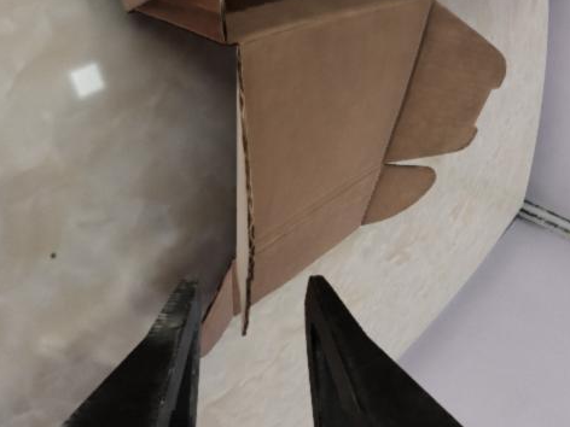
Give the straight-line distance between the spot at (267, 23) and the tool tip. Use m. Looks like 0.08 m.
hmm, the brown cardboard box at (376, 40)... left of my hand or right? I'd say right.
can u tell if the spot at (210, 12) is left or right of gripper From what I can see, left.
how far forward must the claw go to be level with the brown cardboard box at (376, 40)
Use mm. Around 59 mm forward.
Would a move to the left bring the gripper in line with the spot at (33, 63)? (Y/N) Y.
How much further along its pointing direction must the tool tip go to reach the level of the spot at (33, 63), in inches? It's 2 in.
